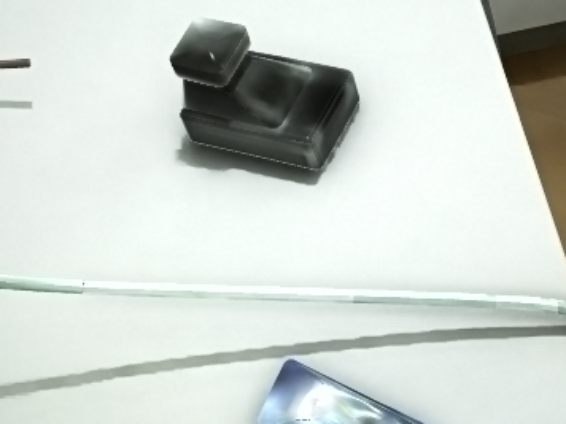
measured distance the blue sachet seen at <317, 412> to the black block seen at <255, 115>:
20.4 cm
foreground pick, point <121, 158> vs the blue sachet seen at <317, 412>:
The blue sachet seen at <317, 412>
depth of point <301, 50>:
111.8 cm
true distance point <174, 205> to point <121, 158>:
5.4 cm
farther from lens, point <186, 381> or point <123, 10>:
Point <123, 10>
